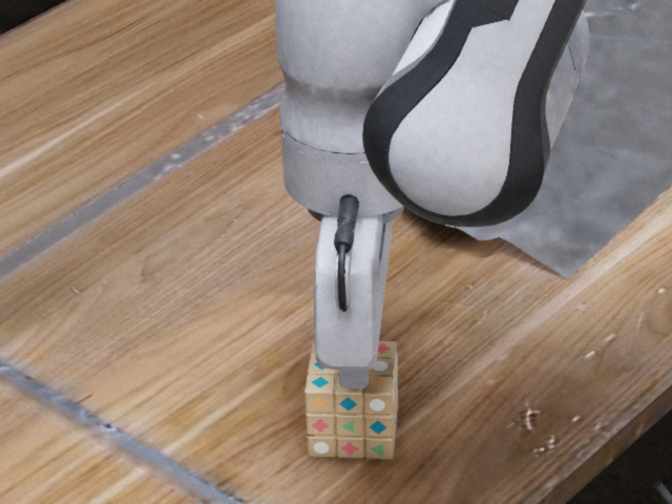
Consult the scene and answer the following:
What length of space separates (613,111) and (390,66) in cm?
55.9

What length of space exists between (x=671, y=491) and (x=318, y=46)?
61.88 inches

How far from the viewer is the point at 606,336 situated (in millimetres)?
1471

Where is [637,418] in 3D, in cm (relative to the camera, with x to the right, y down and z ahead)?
(20.2, 11.1, 140.4)

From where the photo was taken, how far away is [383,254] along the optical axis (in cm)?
128.7

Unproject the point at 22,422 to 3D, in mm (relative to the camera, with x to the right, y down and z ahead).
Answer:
(-211, 115, 1413)

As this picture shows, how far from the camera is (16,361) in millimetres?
1468

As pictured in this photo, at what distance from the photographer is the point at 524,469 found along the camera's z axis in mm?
1358

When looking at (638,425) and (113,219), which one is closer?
(638,425)

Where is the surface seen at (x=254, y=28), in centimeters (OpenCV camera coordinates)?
(-7.2, -19.7, 185.2)

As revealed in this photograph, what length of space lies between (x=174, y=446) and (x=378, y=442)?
137mm

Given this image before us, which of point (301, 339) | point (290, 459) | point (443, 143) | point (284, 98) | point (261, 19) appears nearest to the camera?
point (443, 143)

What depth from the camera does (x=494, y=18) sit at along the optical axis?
1062 millimetres

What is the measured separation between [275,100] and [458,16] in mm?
689

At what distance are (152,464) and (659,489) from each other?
84.8cm

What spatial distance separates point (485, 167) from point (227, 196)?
56.2 cm

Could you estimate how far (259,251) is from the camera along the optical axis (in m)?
1.570

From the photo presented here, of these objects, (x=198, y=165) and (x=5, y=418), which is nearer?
(x=5, y=418)

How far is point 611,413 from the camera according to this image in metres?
1.402

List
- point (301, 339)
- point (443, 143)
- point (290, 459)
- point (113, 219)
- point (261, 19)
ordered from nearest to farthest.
1. point (443, 143)
2. point (290, 459)
3. point (301, 339)
4. point (113, 219)
5. point (261, 19)

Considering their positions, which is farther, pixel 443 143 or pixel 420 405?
pixel 420 405

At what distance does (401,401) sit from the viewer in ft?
4.655

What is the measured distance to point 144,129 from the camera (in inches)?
67.65
